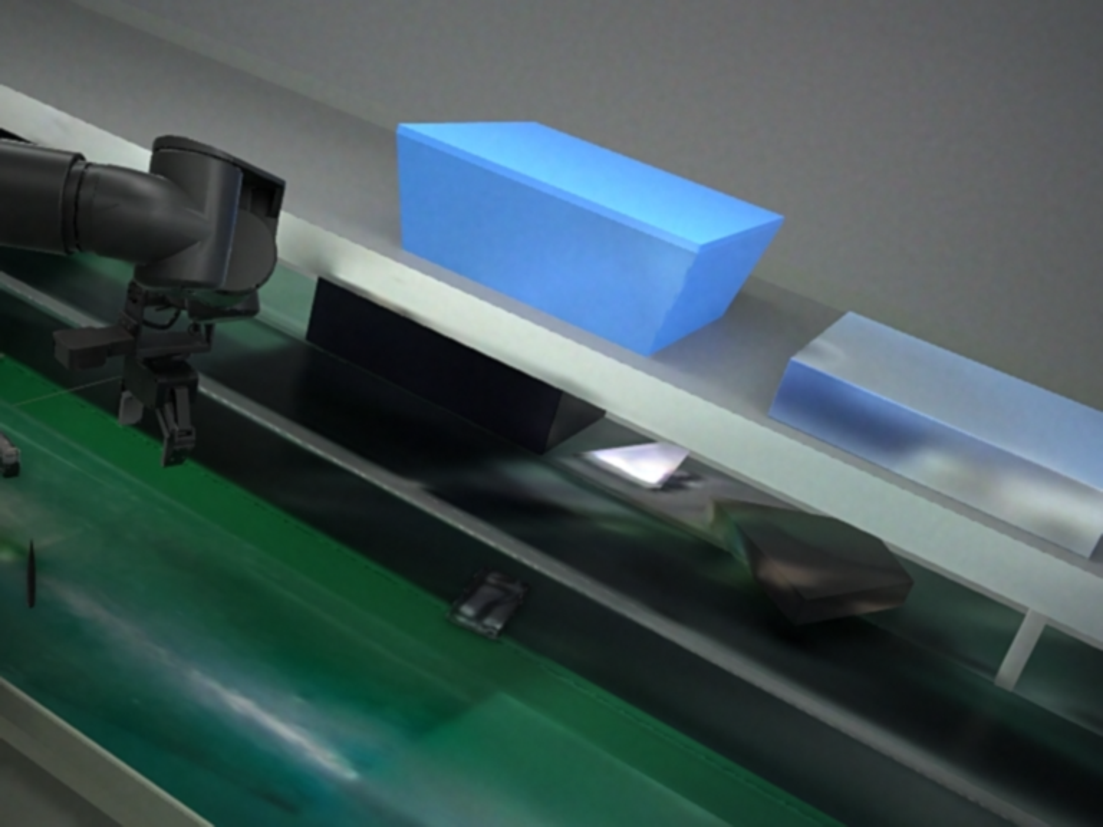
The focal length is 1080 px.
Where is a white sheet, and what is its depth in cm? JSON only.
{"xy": [655, 464], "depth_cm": 207.1}
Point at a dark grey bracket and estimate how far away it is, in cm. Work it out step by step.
Pixel: (494, 600)
Opposite edges: (465, 587), (512, 618)
Size in pixels = √((512 − 465)² + (618 − 587)²) = 56 px
True size ≈ 8.1 cm
Depth = focal length × true size / size in pixels = 1080 × 8.1 / 56 = 156.2 cm
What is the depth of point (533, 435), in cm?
195.7
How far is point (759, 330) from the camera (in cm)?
141.9
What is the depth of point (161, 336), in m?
1.274
